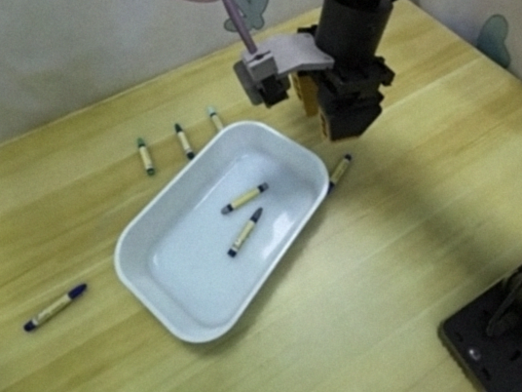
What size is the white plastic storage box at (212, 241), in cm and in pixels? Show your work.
Physical size ≈ 24.7 cm
Opposite edges: (148, 308), (304, 147)
Size in pixels = √((304 − 148)² + (308 − 147)²) = 224 px
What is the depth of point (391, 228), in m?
0.386
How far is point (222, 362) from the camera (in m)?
0.325
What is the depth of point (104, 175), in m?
0.449
